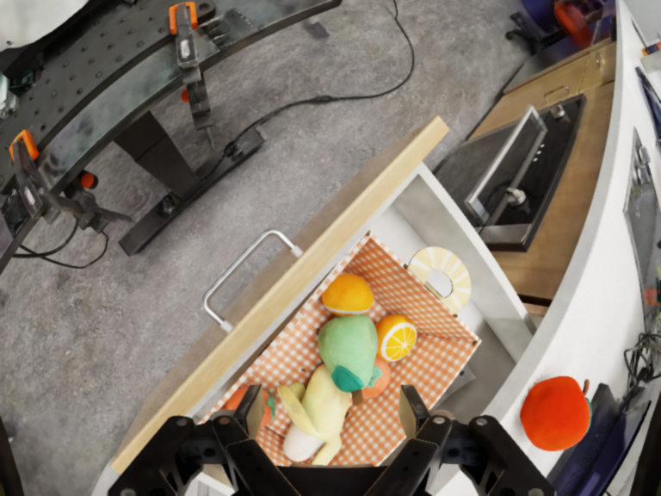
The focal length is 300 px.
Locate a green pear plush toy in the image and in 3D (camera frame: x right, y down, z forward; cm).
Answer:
(349, 353), at (1.8, 10.3, 27.5)

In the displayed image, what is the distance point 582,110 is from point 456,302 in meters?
0.712

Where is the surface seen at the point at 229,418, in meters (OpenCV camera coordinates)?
(-0.044, 0.074, 0.108)

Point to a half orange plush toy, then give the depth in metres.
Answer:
(395, 330), 0.311 metres

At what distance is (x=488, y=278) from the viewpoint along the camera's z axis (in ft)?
1.053

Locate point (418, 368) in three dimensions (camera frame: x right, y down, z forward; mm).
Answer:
(102, 139, 313)

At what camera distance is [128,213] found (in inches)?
34.99

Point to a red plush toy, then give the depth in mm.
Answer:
[552, 428], 189 mm

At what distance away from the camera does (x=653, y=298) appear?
0.399 metres

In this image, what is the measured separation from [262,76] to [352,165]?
519 millimetres

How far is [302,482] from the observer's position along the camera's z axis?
0.076 m

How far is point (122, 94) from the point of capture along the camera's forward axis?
0.208 meters

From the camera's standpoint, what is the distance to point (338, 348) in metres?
0.280

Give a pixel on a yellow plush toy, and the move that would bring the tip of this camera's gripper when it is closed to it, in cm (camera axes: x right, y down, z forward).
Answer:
(321, 416), offset (-1.0, 9.2, 11.8)

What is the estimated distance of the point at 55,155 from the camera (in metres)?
0.189

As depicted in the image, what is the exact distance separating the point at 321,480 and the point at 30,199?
0.276 m

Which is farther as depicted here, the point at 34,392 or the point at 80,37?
the point at 34,392

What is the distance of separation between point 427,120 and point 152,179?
3.863ft

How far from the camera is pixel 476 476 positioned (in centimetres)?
8.8

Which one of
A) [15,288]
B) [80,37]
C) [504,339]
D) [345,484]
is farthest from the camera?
[15,288]

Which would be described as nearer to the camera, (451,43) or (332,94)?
(332,94)
